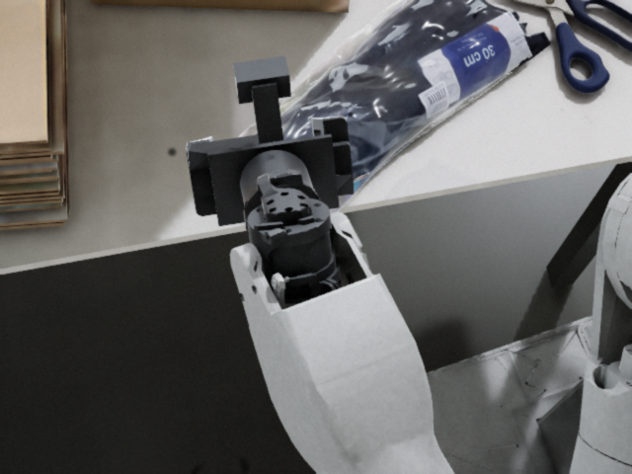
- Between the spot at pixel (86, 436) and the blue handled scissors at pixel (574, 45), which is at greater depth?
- Farther: the spot at pixel (86, 436)
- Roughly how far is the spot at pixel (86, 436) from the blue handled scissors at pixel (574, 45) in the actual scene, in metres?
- Estimated: 1.19 m.
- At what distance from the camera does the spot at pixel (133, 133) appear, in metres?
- The spot at pixel (133, 133) sits about 1.51 m away.
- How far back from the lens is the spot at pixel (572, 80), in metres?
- The spot at pixel (572, 80) sits about 1.53 m away.
